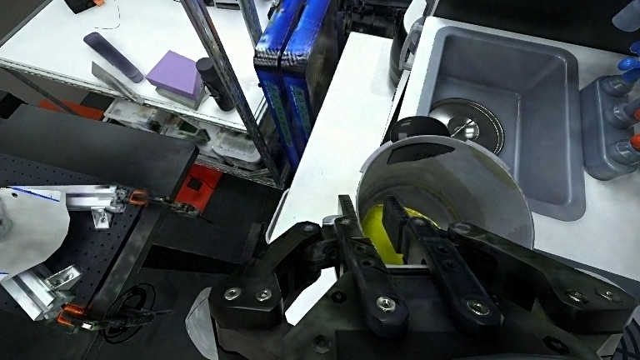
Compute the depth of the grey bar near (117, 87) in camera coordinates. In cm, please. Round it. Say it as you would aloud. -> one hundred fifteen centimetres
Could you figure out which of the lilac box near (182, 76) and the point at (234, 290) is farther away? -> the lilac box near (182, 76)
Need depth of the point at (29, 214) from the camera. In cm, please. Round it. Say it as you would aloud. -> forty-five centimetres
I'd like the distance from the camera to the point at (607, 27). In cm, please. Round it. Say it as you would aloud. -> thirty-two centimetres
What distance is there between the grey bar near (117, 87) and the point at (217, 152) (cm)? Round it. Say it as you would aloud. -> fifty-five centimetres
